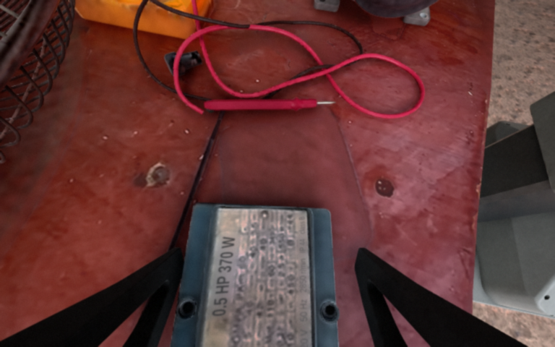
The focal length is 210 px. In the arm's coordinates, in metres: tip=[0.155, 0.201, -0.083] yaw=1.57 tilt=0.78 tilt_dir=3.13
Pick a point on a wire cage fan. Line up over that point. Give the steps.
Wire cage fan: pixel (31, 20)
Where the gripper would land: (269, 256)
Offset right in the image ≈ -0.110 m
Offset up in the image ≈ 0.095 m
Image right, in the arm's axes = (cos(yaw), sin(yaw)) = (cos(1.57), sin(1.57)) = (0.001, 1.000)
Image up, in the arm's axes = (-sin(yaw), cos(yaw)) = (-1.000, 0.001)
Move = offset right * image right + offset up * image up = -0.110 * (0.001, 1.000) + 0.095 * (-1.000, 0.001) = (-0.095, -0.110) m
New position = tip + move = (0.155, 0.201) + (-0.095, -0.110) = (0.060, 0.091) m
Distance to move = sqrt((-0.095)^2 + (-0.110)^2) = 0.145 m
Lined up already (within 0.02 m)? 0.145 >= 0.02, so no
